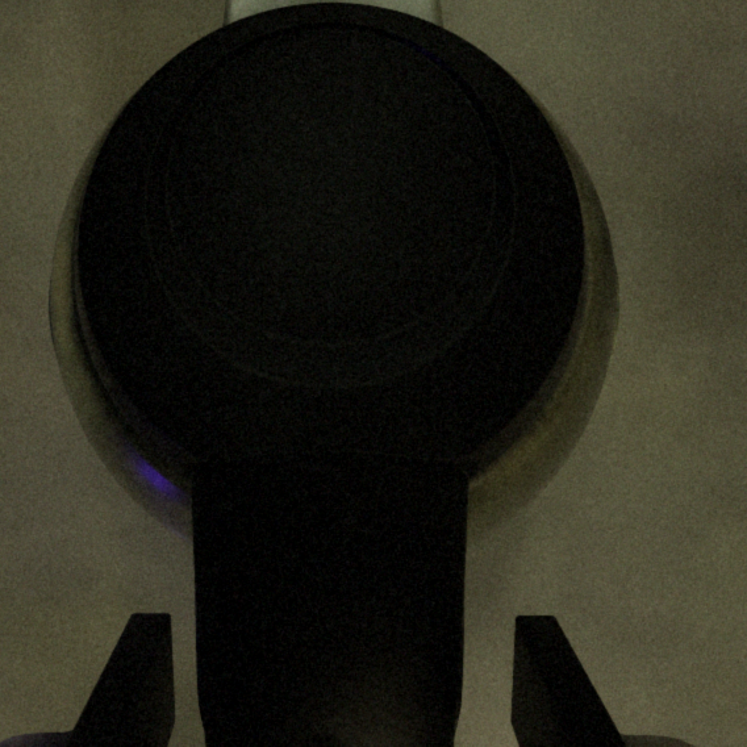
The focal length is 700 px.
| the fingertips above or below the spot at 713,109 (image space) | below |
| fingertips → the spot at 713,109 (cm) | 29 |
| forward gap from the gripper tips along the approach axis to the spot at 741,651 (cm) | 16 |
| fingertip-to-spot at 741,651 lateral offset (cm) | 18 to the right |
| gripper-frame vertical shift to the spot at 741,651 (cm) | 10 down |
